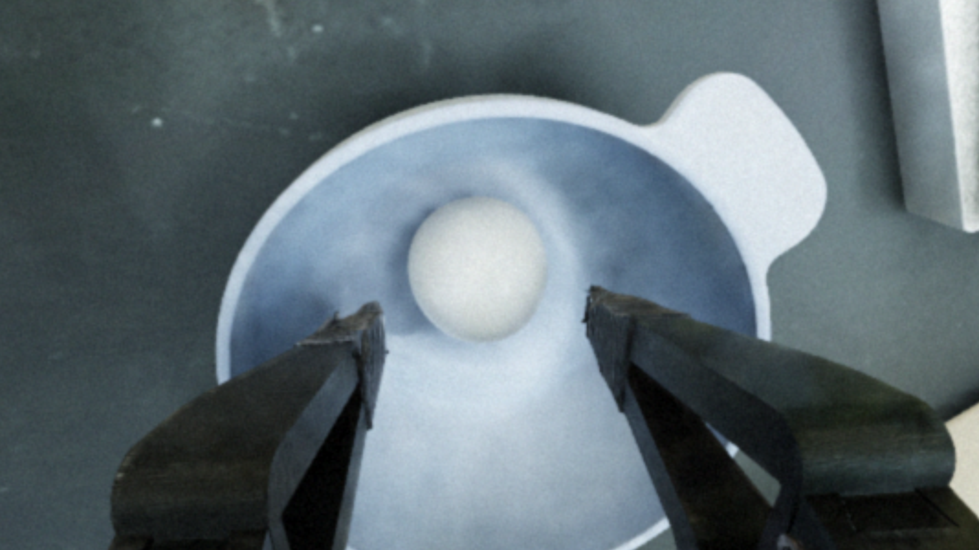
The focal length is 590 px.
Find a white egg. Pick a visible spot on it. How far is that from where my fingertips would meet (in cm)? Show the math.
Where the fingertips would meet: pixel (481, 308), depth ~ 15.1 cm
White egg: pixel (453, 259), depth ~ 14.5 cm
Ahead = object depth - fingertip depth = 14.5 - 15.1 = -0.6 cm
Right of the fingertips ~ -0.7 cm
Down from the fingertips ~ -1.2 cm
Total distance = sqrt(ahead**2 + right**2 + down**2) = sqrt((-0.6)**2 + (-0.7)**2 + (-1.2)**2) = 1.5 cm
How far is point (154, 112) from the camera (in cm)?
15.8
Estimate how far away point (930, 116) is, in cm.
14.8
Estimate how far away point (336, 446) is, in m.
0.12
